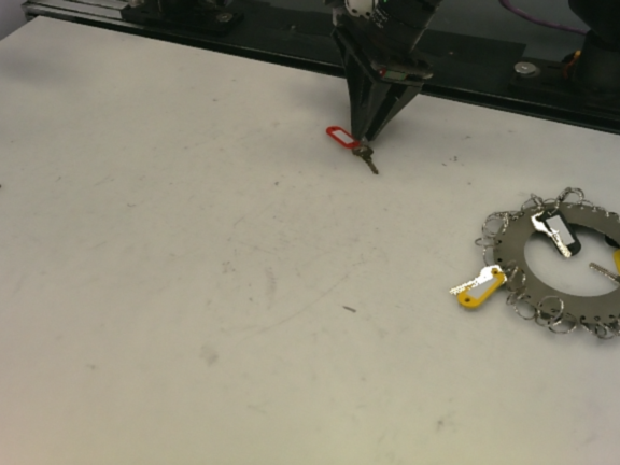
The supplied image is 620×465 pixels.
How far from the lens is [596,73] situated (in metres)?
0.691

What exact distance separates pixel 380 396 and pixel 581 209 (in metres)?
0.281

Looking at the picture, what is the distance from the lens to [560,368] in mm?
485

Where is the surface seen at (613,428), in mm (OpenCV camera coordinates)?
(223, 145, 449)

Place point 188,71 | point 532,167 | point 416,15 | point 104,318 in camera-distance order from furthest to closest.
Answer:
1. point 188,71
2. point 532,167
3. point 416,15
4. point 104,318

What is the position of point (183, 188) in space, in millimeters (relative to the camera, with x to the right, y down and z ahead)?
(-142, -49, 650)

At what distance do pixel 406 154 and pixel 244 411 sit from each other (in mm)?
352

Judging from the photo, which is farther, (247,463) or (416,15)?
(416,15)

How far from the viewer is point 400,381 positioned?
480mm

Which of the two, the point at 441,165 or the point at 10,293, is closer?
the point at 10,293

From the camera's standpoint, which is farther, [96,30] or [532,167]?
[96,30]

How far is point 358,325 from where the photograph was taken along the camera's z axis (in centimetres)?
51.8

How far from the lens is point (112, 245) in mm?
594

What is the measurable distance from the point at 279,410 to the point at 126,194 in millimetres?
317

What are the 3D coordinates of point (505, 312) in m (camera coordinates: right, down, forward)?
(0.170, 0.070, 0.523)

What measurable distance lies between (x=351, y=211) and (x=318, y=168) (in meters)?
0.078

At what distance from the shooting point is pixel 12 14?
995 mm

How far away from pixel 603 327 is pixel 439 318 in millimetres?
131

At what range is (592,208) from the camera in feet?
1.921

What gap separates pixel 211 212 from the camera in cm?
62.3

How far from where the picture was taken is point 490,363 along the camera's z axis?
1.606 feet

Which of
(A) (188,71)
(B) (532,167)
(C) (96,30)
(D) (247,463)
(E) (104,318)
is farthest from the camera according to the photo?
(C) (96,30)

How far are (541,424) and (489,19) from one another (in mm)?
627
